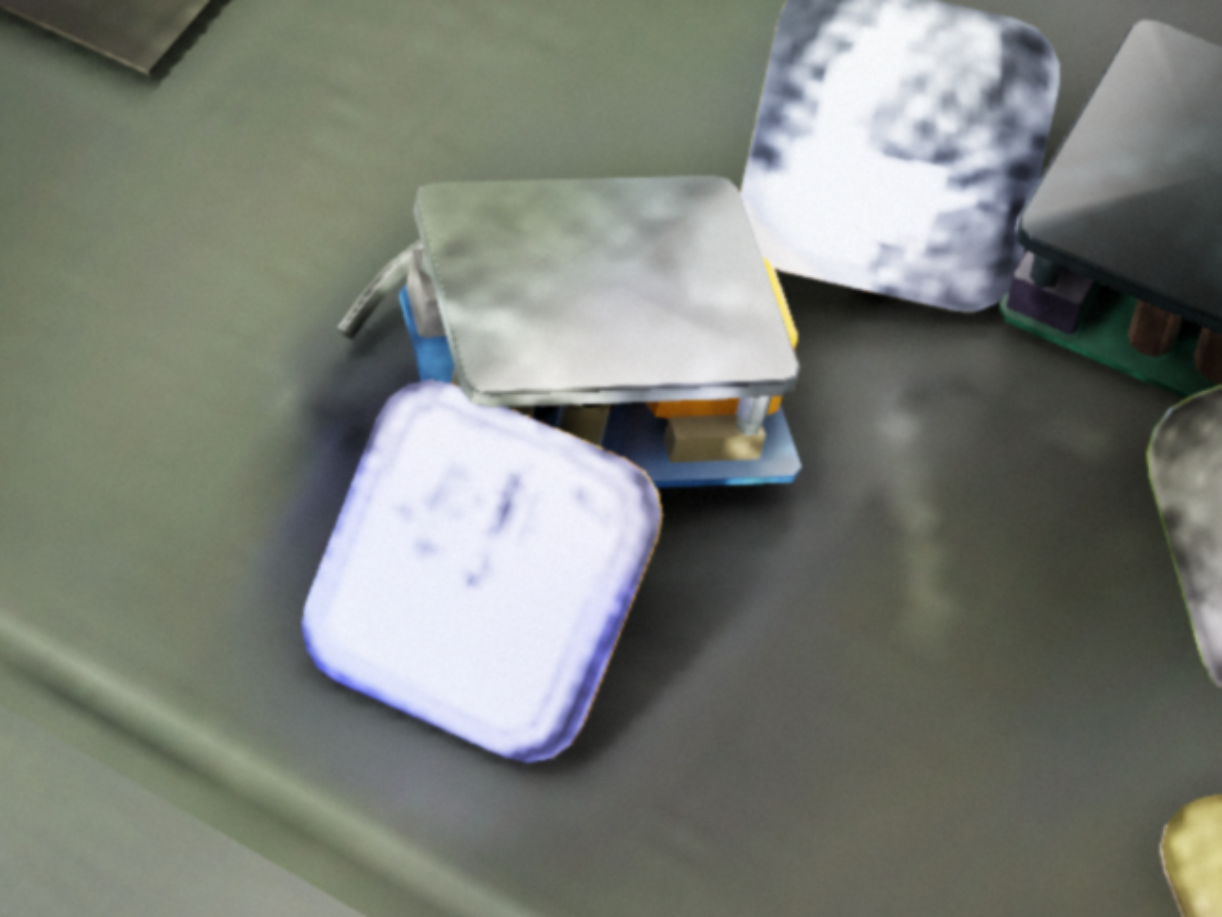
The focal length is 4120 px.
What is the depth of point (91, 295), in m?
0.558
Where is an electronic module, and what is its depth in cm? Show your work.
Location: (517, 406)
Endpoints: (525, 762), (596, 179)
Apparent size = √((596 - 525)² + (762 - 179)²) = 587 px
Actual size ≈ 7.9 cm
Depth = focal length · actual size / apparent size = 4120 · 7.9 / 587 = 55.4 cm
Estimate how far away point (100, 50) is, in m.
0.580
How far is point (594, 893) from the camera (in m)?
0.503
